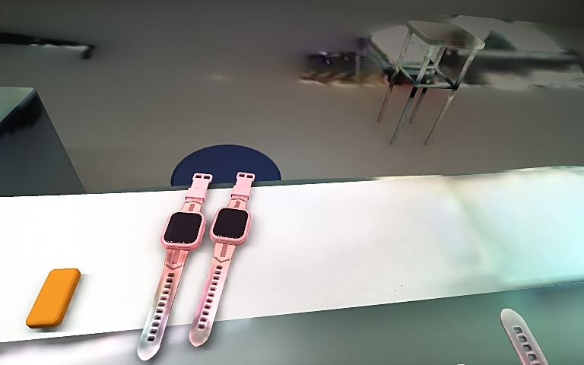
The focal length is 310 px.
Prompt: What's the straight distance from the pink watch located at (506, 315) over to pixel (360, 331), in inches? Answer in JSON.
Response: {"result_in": 5.1}

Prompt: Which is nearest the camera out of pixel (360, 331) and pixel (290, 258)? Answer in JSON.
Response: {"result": "pixel (360, 331)"}

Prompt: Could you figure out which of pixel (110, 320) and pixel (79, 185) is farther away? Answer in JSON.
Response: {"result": "pixel (79, 185)"}

